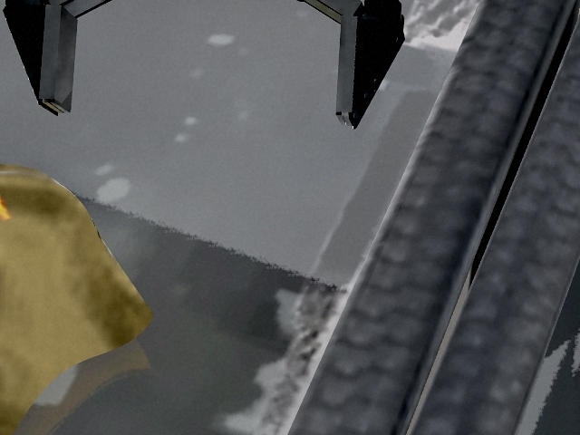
The depth of the point at x=363, y=62 is 63.0 cm.
The point at x=106, y=307 has a depth from the camera of 77.7 cm.
The distance of the point at x=365, y=67 from the point at x=371, y=24 is about 1.6 cm.
The camera is separated from the point at x=353, y=89 by 63.0 cm.
